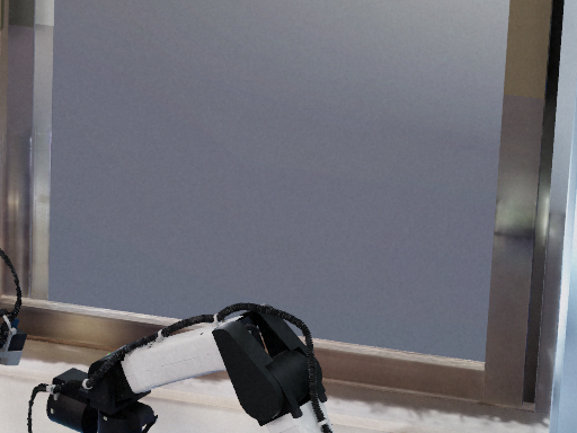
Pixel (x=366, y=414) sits 4.32 m from the camera.
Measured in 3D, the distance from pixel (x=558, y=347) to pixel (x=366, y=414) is 0.78 m.
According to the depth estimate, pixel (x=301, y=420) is 3.91 m from the camera.
